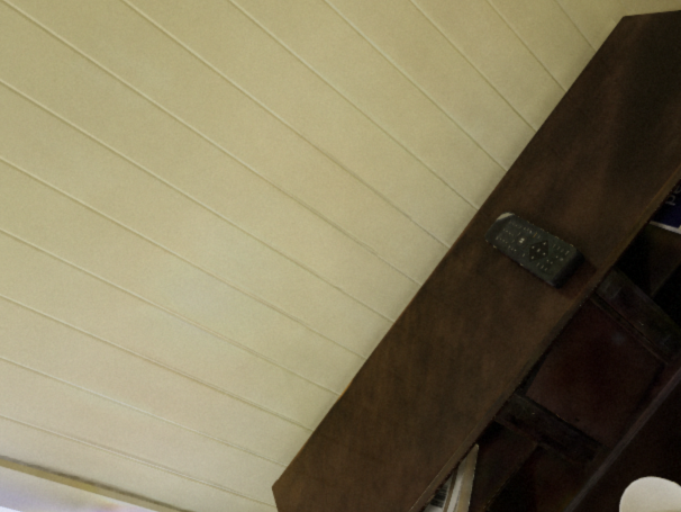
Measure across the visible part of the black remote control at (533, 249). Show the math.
Actual span ≈ 5.6 cm
Edge pixels: (522, 266), (546, 231)
Span in the image = √((546 - 522)² + (266 - 231)²) = 42 px
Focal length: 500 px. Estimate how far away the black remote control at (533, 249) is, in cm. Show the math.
Depth = focal length · actual span / span in the image = 500 · 5.6 / 42 = 66.7 cm
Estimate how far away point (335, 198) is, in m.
0.788
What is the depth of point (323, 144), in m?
0.753
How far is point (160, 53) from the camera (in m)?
0.646
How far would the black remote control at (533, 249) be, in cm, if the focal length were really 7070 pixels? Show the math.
Depth = focal length · actual span / span in the image = 7070 · 5.6 / 42 = 942.7 cm
